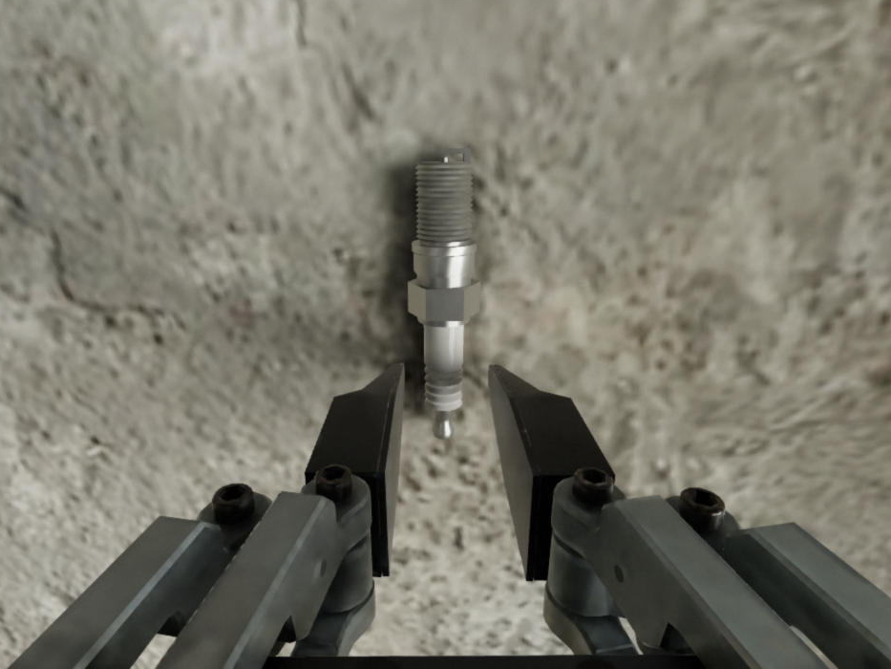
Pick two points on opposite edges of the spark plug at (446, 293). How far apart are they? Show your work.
Actual size ≈ 1.8 cm
Edges: (408, 293), (480, 293)
Size in the image = 480 − 408 = 72 px
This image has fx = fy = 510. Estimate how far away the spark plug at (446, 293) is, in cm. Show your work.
Depth = focal length × actual size ÷ size in the image = 510 × 1.8 ÷ 72 = 12.8 cm
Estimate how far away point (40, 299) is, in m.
0.14
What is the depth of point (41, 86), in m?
0.12
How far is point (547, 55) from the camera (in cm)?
12.0
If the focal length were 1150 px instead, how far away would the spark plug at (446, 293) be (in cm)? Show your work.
Depth = focal length × actual size ÷ size in the image = 1150 × 1.8 ÷ 72 = 28.8 cm
